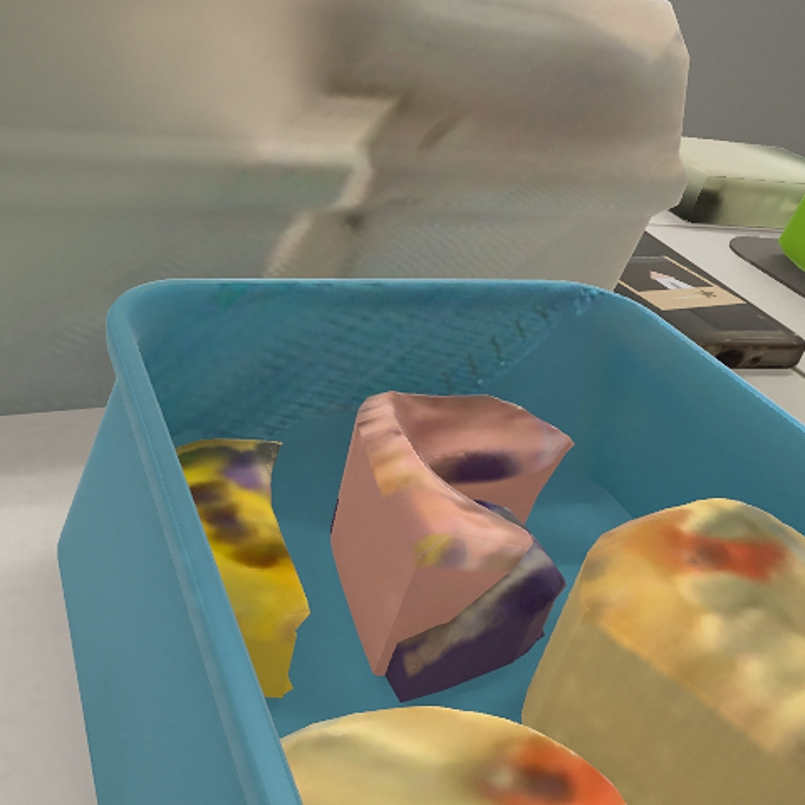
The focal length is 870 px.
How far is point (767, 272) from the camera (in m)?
0.447
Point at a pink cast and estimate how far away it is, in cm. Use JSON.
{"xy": [482, 574], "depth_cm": 15.7}
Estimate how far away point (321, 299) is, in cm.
18.7
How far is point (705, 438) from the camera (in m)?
0.191
